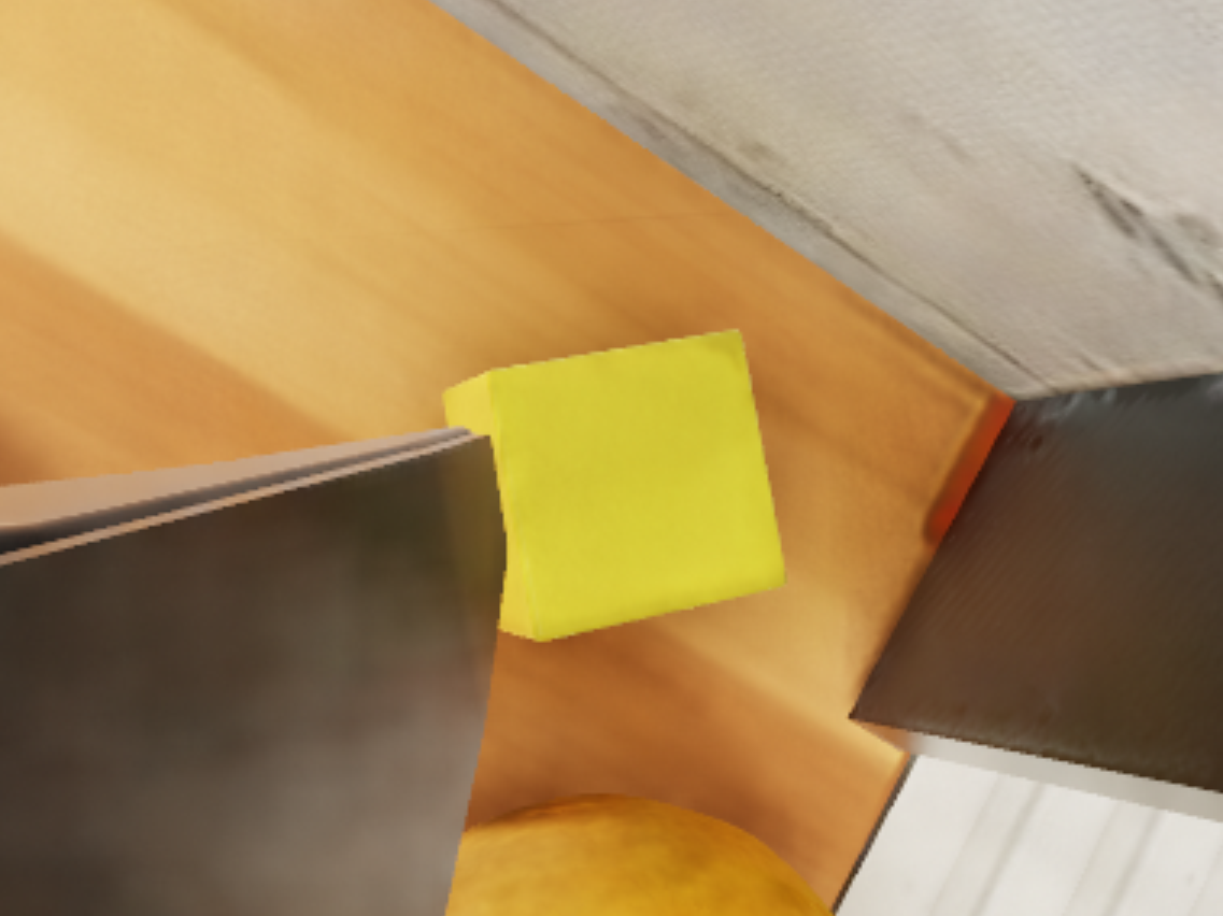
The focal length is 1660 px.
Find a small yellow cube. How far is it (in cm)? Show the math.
Location: (643, 456)
Endpoints: (590, 354), (638, 618)
Apparent span = √((638 - 590)² + (618 - 354)²) = 268 px
Real span ≈ 2.9 cm
Depth = focal length · real span / apparent span = 1660 · 2.9 / 268 = 18.0 cm
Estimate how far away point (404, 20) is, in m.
0.20
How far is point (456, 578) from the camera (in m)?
0.09
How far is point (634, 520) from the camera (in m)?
0.18
